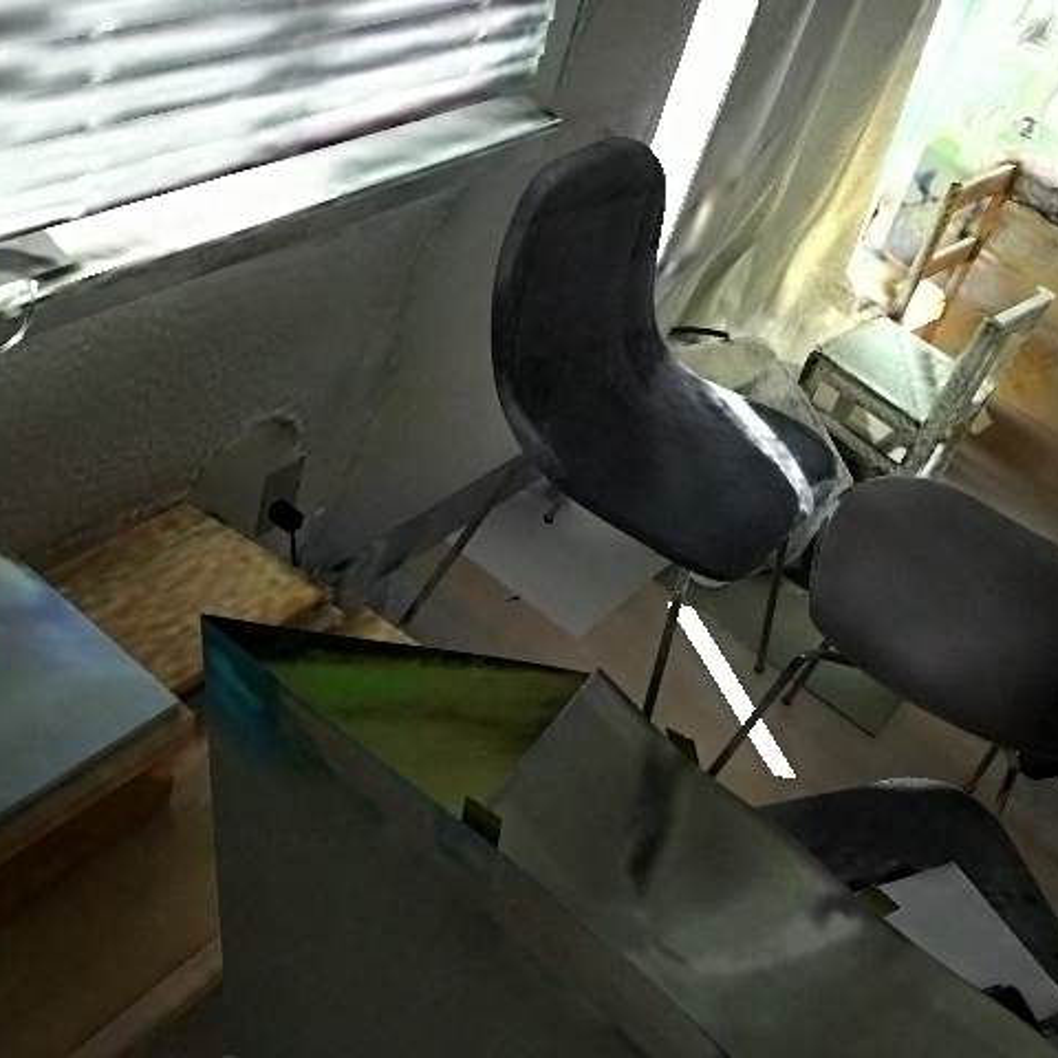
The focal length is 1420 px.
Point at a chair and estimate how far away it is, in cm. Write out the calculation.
Location: (743, 479)
Endpoints: (494, 377), (828, 493)
Apparent size = √((828 - 494)² + (493 - 377)²) = 354 px
Physical size ≈ 53.6 cm
Depth = focal length × physical size / apparent size = 1420 × 53.6 / 354 = 215.0 cm
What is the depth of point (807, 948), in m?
1.023
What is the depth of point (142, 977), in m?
1.265
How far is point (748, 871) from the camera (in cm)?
104.1
